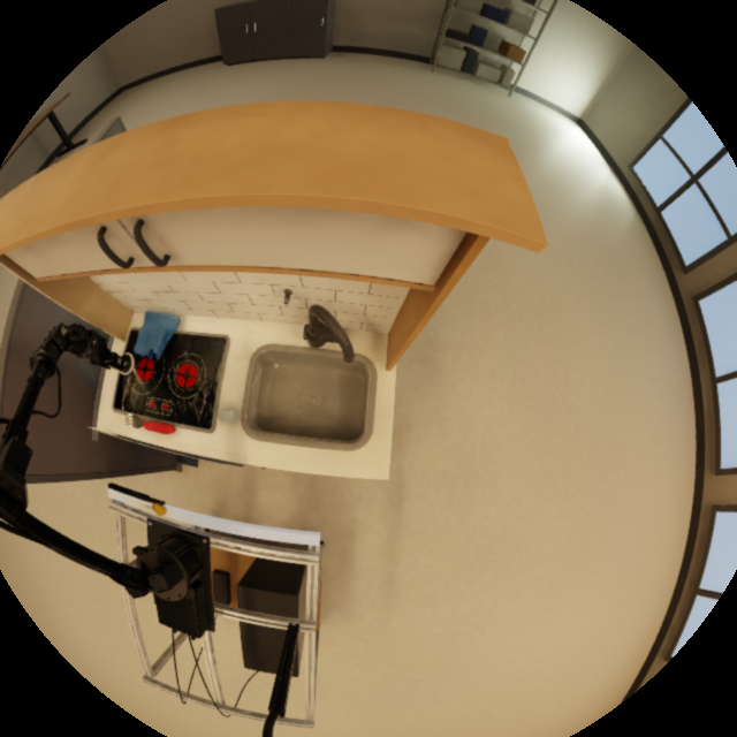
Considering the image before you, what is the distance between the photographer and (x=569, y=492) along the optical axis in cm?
105.4

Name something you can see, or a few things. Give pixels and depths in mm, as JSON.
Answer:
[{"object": "blue cloth", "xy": [147, 344], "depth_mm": 493}]

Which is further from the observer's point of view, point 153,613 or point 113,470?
point 153,613

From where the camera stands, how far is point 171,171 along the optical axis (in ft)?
0.372

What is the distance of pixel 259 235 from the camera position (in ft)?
0.678

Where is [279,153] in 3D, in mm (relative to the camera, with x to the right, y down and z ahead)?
(-48, -116, 121)

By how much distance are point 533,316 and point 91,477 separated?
1.784 metres

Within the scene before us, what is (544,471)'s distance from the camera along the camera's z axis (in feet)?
3.502

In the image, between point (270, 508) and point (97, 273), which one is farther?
point (270, 508)

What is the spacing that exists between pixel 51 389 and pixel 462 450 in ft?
4.276

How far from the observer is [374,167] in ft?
0.405

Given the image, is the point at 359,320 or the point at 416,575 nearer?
the point at 359,320

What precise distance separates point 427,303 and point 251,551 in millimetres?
490

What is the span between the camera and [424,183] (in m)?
0.124

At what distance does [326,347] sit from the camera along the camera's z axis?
1.793 feet

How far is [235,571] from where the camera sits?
0.771 meters

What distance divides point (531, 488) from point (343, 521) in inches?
31.60

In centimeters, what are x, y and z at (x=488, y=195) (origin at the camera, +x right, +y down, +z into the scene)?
(6.5, -9.4, 12.8)
